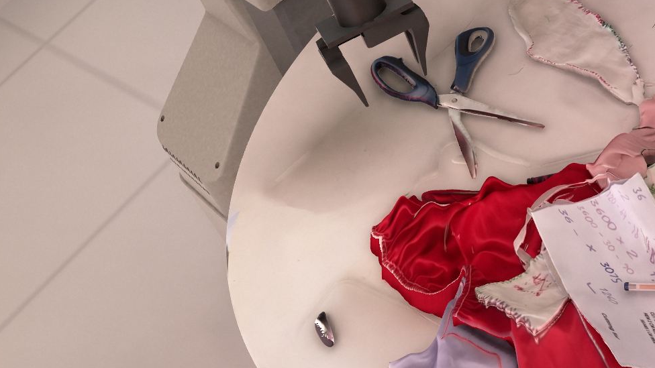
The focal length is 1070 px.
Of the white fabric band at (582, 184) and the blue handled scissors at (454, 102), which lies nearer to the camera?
The white fabric band
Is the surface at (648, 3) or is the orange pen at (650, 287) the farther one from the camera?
The surface at (648, 3)
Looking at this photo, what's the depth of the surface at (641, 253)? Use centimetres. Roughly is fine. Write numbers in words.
Ninety-six centimetres
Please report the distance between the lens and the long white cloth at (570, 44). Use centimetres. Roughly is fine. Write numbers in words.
One hundred twenty-three centimetres
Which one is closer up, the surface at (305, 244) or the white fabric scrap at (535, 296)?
The white fabric scrap at (535, 296)
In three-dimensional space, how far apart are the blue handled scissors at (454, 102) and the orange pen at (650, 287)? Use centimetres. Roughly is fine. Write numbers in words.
Thirty-eight centimetres
